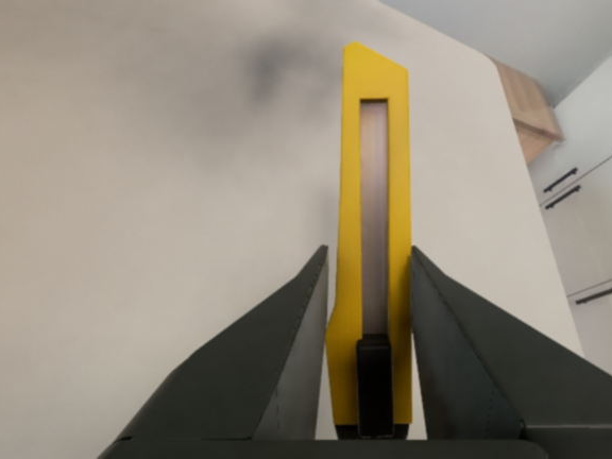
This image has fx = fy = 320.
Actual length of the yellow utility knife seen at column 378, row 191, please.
About 13.5 cm.
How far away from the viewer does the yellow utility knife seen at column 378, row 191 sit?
About 11.7 cm from the camera.
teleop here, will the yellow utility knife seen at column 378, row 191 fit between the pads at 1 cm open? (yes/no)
No.
